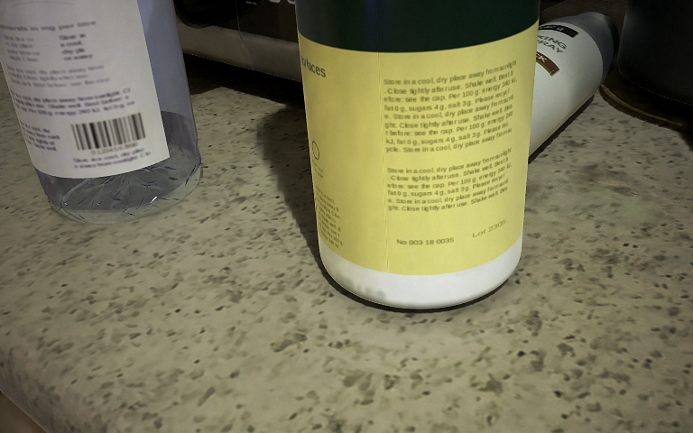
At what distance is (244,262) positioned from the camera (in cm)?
30.9

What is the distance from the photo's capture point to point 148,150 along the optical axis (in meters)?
0.329

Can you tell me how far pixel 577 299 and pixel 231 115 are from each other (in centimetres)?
26.5

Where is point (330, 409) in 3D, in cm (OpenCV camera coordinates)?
(-0.5, 6.3, 23.0)

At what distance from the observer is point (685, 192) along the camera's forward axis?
33.6cm

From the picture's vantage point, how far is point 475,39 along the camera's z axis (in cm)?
21.6

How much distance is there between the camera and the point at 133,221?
34.6cm

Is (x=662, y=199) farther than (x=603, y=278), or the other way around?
(x=662, y=199)

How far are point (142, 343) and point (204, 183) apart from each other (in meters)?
0.128

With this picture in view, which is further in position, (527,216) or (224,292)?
(527,216)

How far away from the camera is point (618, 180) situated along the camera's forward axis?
0.350m

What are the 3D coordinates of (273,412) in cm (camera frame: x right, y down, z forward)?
(-2.4, 6.4, 23.1)

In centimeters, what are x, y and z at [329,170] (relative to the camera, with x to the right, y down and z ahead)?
(-0.6, -1.7, 25.4)

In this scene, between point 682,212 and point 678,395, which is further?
point 682,212

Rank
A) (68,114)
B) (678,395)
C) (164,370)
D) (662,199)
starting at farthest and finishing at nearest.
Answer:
1. (662,199)
2. (68,114)
3. (164,370)
4. (678,395)

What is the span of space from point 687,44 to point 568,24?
64mm

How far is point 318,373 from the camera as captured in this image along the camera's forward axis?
245 millimetres

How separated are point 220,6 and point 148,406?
11.23 inches

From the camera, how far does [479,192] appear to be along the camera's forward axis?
24.4 cm

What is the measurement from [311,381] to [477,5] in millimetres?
133

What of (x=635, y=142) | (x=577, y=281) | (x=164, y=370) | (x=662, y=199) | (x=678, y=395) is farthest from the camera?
(x=635, y=142)

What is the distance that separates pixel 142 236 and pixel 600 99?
287 millimetres

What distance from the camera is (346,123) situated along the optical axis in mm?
237
